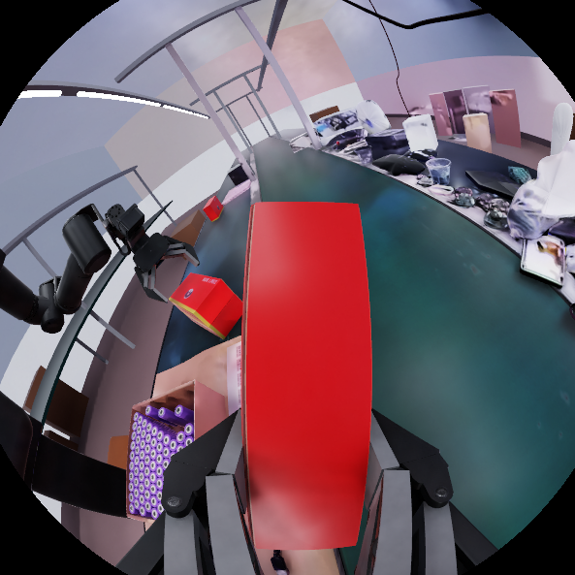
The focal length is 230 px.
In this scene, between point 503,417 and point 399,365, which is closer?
point 503,417

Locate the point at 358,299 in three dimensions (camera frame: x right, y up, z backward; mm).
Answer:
(24, -4, -76)

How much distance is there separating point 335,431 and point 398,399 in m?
0.21

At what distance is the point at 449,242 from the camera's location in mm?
332

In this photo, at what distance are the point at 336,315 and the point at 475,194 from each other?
0.54 m

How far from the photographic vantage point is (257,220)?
0.279 ft

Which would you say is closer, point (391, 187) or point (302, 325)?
point (302, 325)

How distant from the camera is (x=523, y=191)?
0.23m

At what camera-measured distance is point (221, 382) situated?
0.36 meters

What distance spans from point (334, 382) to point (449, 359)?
24.2 cm

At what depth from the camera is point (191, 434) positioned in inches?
9.24

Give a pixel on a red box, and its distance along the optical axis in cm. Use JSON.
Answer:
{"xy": [284, 449], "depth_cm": 6.4}

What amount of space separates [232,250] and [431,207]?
0.57 meters

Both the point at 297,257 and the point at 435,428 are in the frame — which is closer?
the point at 297,257

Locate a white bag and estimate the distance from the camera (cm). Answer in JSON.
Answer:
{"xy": [538, 198], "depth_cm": 19.6}

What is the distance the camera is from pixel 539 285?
0.19 metres

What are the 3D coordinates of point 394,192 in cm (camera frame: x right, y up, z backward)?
(27.6, 24.7, -51.9)

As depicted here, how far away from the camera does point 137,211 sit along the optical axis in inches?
12.13

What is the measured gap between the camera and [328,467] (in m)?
0.06
